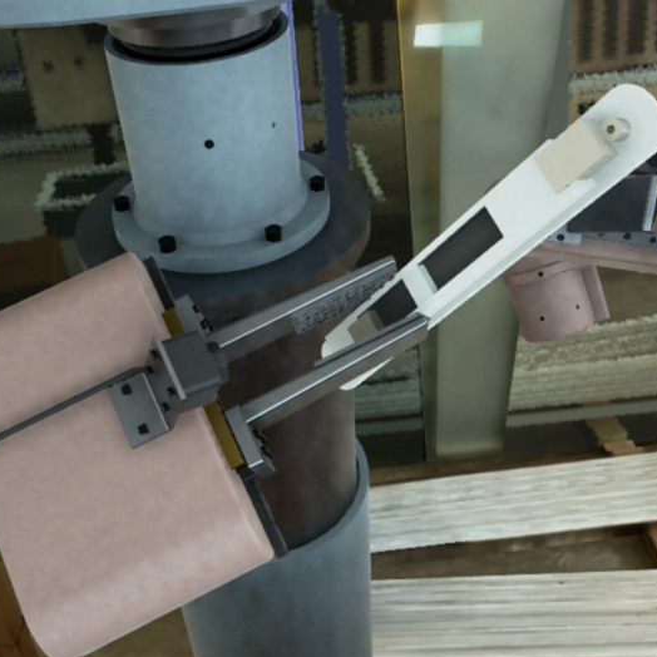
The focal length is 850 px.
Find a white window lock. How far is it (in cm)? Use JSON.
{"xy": [623, 143], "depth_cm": 29.8}
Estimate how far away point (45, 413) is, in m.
0.34
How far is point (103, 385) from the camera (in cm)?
34.3
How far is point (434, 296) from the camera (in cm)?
35.3
